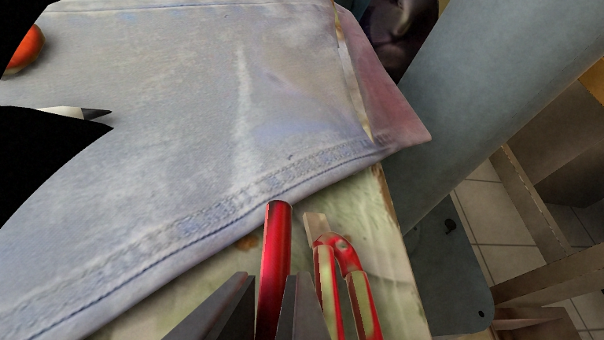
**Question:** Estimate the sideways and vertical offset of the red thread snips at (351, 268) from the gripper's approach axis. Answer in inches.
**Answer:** right: 1.1 inches / up: 0.4 inches

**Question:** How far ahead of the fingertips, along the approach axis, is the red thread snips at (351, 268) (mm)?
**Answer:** 24 millimeters

